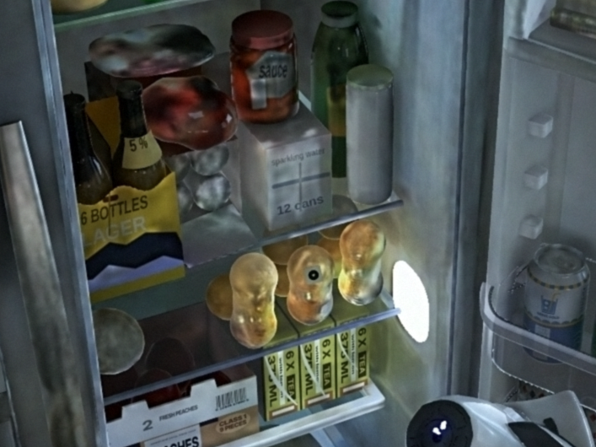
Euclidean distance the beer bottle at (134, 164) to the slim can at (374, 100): 30 cm
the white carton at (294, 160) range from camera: 162 cm
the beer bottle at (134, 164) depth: 149 cm
